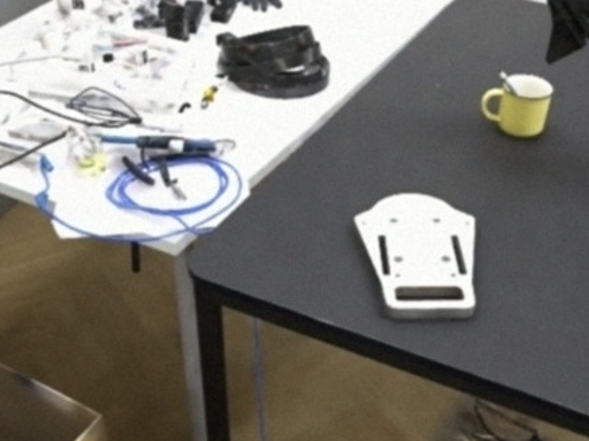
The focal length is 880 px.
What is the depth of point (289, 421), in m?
2.047
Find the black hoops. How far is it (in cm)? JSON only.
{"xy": [280, 94], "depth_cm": 174.8}
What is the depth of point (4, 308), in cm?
229.7
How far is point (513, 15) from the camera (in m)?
2.093
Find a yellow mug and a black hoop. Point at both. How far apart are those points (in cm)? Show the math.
Yellow mug: pixel (513, 114), depth ≈ 161.4 cm
Black hoop: pixel (234, 50), depth ≈ 174.2 cm
Offset in the image plane ≈ 54.9 cm
Depth offset = 174.2 - 161.4 = 12.8 cm
Straight-line distance = √(offset in the image plane² + depth offset²) = √(54.9² + 12.8²) = 56.4 cm
